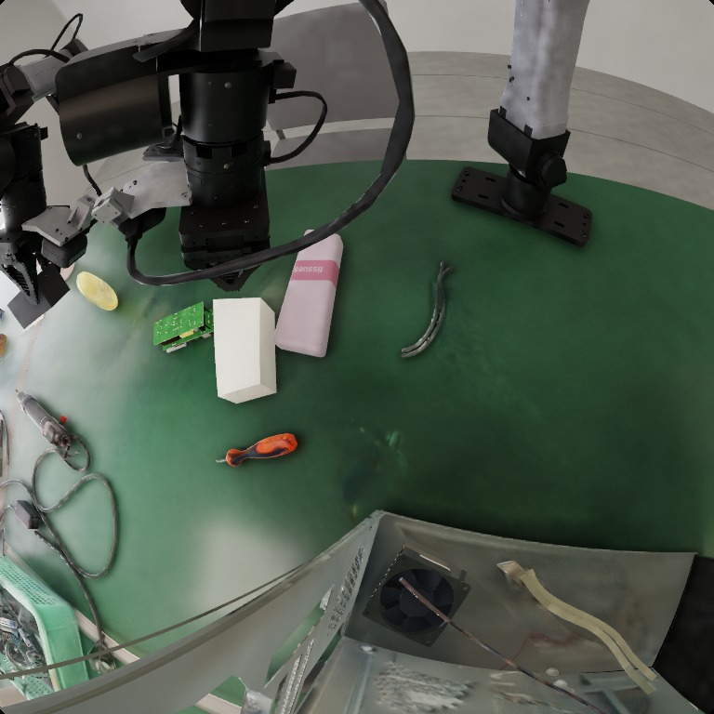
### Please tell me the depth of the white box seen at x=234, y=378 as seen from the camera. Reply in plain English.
By my estimate, the white box seen at x=234, y=378 is 36.0 cm from the camera.

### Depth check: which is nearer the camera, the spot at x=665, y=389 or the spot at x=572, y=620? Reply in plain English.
Of the spot at x=572, y=620 and the spot at x=665, y=389, the one nearer the lens is the spot at x=572, y=620.

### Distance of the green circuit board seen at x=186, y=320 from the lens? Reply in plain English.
The green circuit board seen at x=186, y=320 has a depth from the camera of 41.3 cm.

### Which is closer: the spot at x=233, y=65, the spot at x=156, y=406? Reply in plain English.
For the spot at x=233, y=65 versus the spot at x=156, y=406, closer to the camera is the spot at x=233, y=65.

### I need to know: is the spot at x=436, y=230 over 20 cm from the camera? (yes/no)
Yes.

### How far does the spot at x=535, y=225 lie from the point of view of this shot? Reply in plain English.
The picture puts the spot at x=535, y=225 at a depth of 39.1 cm.

